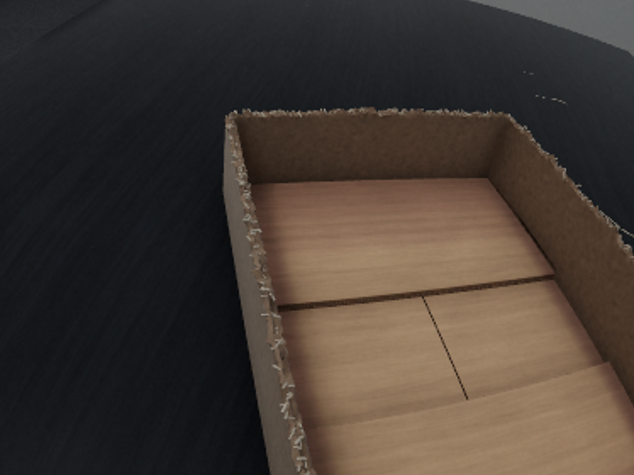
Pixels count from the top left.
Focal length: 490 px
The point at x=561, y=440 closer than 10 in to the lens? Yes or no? Yes
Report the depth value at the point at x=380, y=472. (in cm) Approximately 15.3 cm
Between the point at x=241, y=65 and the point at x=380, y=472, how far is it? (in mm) Approximately 334 mm
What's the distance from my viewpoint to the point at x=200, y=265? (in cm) Approximately 22.2 cm
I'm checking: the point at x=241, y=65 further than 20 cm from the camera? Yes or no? Yes
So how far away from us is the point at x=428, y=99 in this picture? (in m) Approximately 0.382 m
